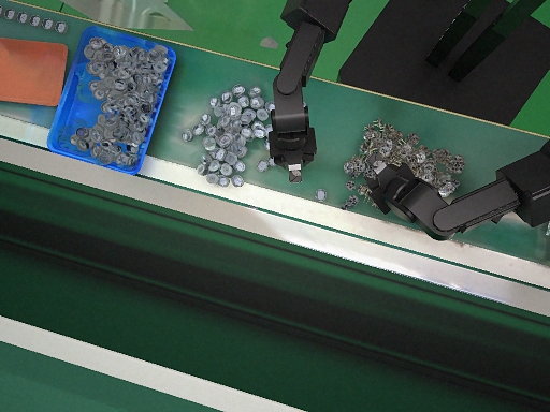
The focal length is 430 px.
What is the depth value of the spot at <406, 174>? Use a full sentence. Looking through the camera, the spot at <406, 174> is about 89.9 cm away.
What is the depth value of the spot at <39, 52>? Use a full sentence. Looking through the camera, the spot at <39, 52> is about 109.7 cm away.
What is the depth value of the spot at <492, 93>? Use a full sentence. Looking through the camera, the spot at <492, 93> is about 151.7 cm away.
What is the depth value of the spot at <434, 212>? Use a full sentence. Looking through the camera, the spot at <434, 212> is about 79.6 cm away.
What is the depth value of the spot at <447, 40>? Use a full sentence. Looking through the camera, the spot at <447, 40> is about 134.9 cm away.
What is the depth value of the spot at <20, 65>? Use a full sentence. Looking through the camera, the spot at <20, 65> is about 109.8 cm away.
